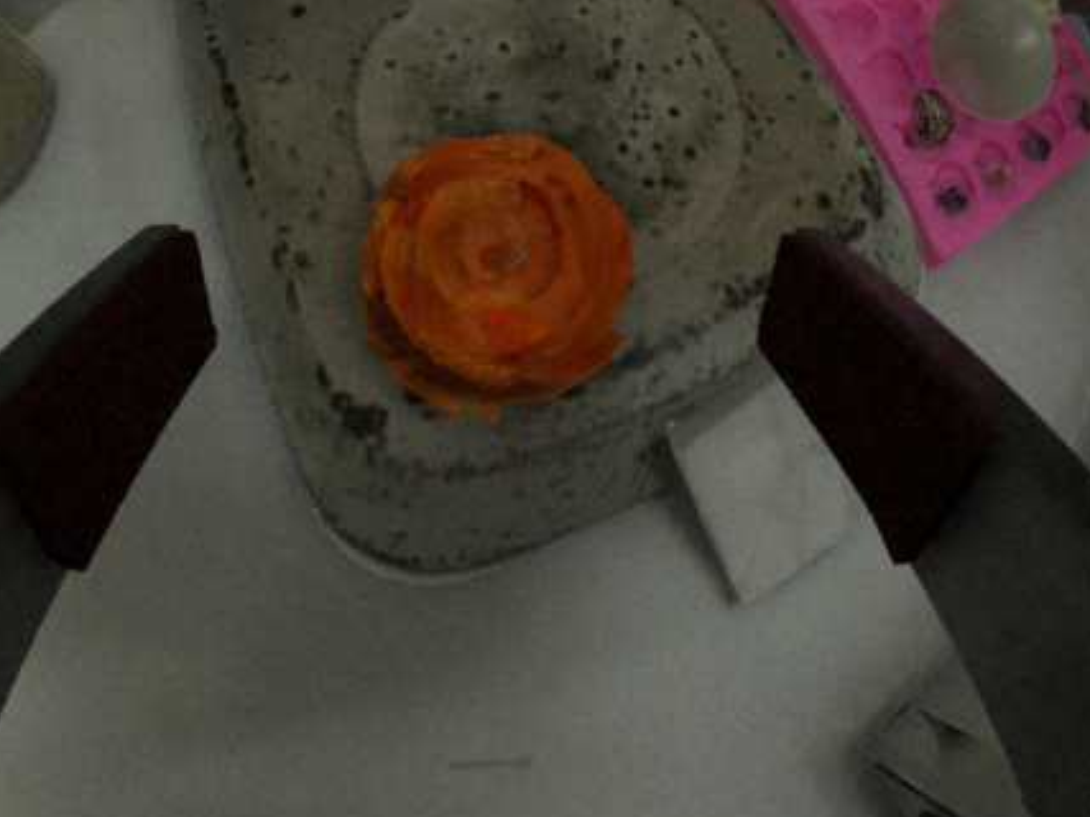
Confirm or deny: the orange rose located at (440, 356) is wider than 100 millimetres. No.
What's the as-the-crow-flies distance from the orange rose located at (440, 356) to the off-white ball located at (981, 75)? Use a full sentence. The vector from the orange rose located at (440, 356) to the off-white ball located at (981, 75) has a length of 176 millimetres.
